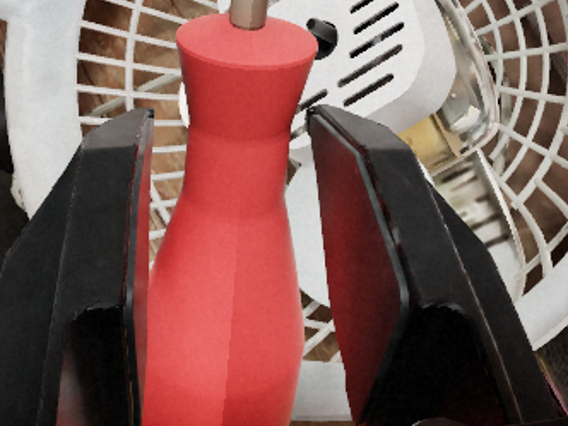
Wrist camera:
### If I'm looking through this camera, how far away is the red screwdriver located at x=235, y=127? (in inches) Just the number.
3.4

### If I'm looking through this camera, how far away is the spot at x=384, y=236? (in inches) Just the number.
2.8

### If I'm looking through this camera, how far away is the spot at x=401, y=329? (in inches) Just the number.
2.6

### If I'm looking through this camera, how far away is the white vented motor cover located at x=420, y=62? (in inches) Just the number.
7.8

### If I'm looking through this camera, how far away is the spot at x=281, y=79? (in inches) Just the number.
3.3

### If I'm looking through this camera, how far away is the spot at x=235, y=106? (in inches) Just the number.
3.3

